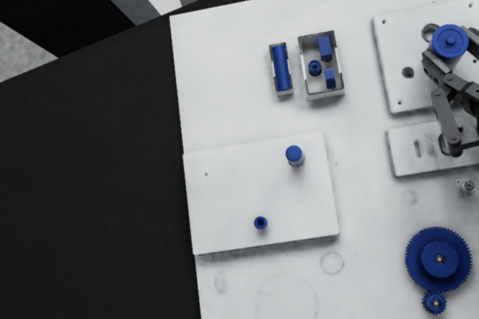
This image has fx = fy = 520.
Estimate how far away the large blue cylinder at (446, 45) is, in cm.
49.1
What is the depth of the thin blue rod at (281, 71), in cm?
59.1
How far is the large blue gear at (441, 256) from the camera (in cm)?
49.6
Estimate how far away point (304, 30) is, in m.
0.570
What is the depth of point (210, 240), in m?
0.528
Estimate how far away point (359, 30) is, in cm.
56.1
